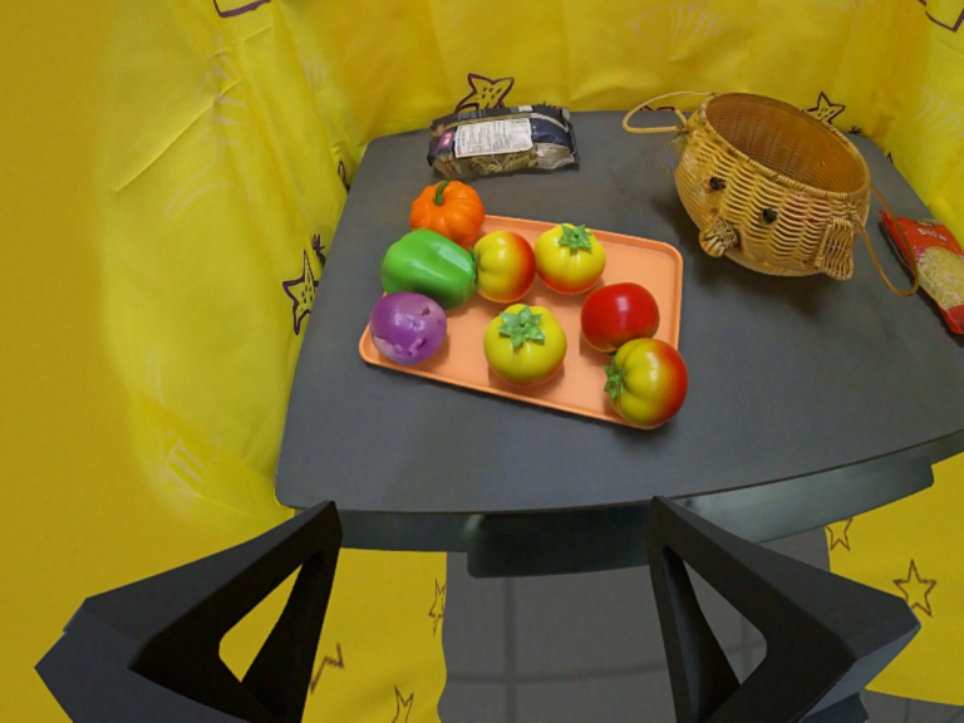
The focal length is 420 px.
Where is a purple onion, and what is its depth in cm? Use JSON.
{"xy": [413, 339], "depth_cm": 36.8}
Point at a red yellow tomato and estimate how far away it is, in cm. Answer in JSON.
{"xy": [643, 369], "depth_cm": 29.7}
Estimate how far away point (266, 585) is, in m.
0.070
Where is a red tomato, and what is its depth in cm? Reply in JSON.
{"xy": [606, 332], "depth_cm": 33.6}
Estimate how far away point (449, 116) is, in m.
0.558
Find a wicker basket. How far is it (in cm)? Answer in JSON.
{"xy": [772, 190], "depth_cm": 29.4}
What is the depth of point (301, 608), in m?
0.088
